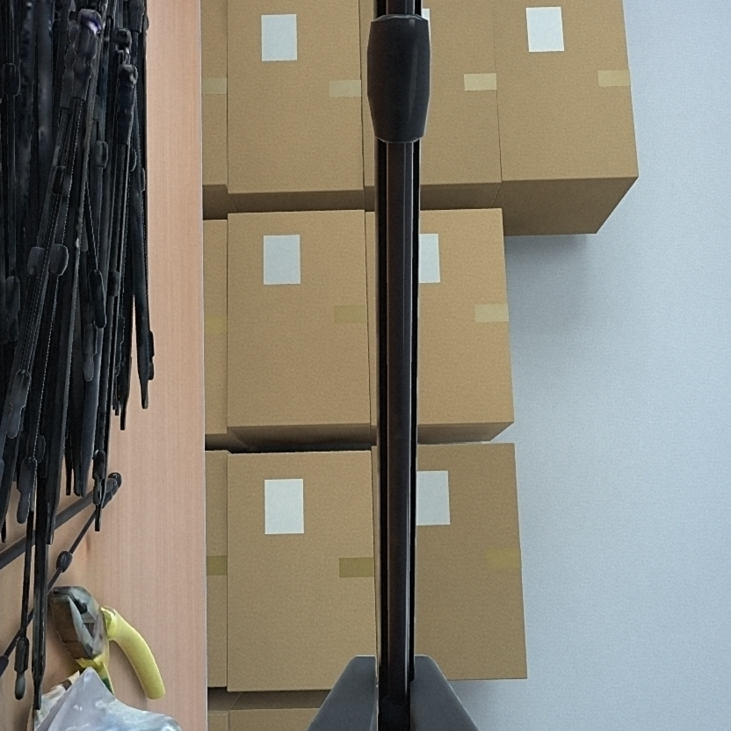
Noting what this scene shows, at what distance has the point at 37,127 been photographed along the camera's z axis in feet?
1.020

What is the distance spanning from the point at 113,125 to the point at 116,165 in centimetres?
1.6

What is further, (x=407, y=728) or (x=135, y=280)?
(x=135, y=280)

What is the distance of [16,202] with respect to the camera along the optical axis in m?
0.302

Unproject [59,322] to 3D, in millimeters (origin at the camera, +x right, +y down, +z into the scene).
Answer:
(-111, -15, 304)

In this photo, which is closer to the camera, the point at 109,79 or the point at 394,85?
the point at 394,85

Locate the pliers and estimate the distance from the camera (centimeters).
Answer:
[72, 615], 37.2 centimeters

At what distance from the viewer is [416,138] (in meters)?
0.075

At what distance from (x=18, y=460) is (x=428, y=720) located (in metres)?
0.268

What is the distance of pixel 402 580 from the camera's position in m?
0.091

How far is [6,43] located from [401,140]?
0.271 metres

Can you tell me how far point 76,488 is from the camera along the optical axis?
13.38 inches

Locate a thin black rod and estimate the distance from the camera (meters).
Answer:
(68, 257), 0.295 meters

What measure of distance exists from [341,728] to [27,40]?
28.7 cm

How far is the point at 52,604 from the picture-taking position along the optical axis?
0.368 meters

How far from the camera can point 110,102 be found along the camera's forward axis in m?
0.346

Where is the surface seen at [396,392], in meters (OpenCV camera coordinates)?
(0.003, 0.003, 0.084)

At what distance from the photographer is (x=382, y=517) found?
9.1 centimetres

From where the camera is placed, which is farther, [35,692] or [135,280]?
[135,280]
